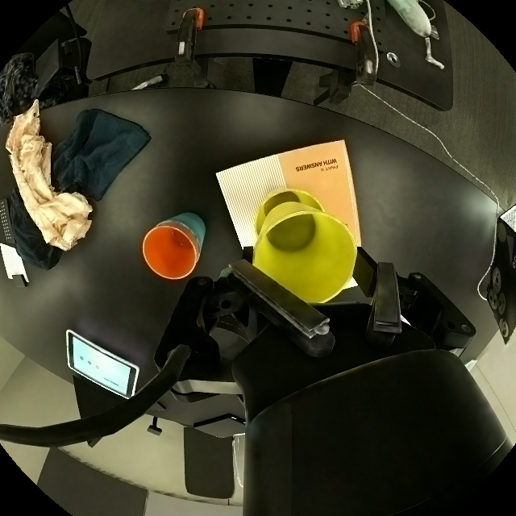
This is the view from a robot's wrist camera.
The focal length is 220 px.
- Sideways, where's the dark blue cloth at 92,148 compared to the fingertips in mm?
- left 323 millimetres
- does the gripper need to shift left to line up with the orange cup at 176,249
- yes
- Which horizontal and vertical shift centers the end effector on the beige cloth at 69,212 in mm?
- left 379 millimetres / up 18 millimetres
- How far must I push the gripper forward so the fingertips line up with the dark blue cloth at 92,148 in mm?
- 173 millimetres
- I'm the arm. In my wrist camera, how far is the dark blue cloth at 92,148 above or below where I'm pointing in mm?
- up 123 millimetres
- How far forward, along the gripper's axis, is the orange cup at 176,249 from the tips of the jaws in mm?
- 156 millimetres
